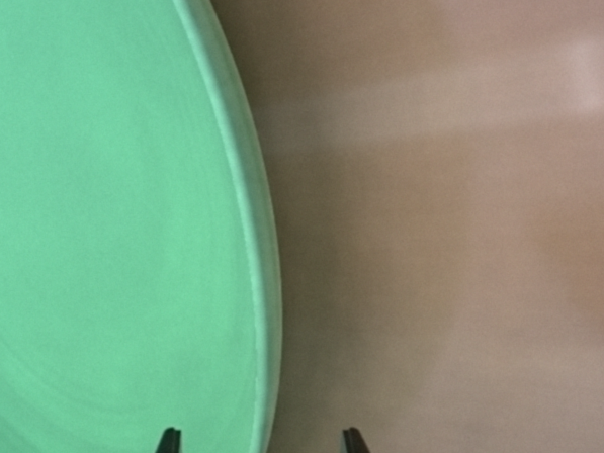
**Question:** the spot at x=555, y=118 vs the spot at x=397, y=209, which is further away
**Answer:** The spot at x=397, y=209.

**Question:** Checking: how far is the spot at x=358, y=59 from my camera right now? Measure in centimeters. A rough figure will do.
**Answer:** 19cm.

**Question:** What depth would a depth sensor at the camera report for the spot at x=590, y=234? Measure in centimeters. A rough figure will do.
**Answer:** 16cm.

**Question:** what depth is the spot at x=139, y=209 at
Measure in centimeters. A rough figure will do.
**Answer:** 25cm.

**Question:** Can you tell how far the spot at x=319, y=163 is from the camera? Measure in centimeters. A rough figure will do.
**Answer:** 20cm.

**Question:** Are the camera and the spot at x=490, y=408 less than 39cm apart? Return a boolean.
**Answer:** True

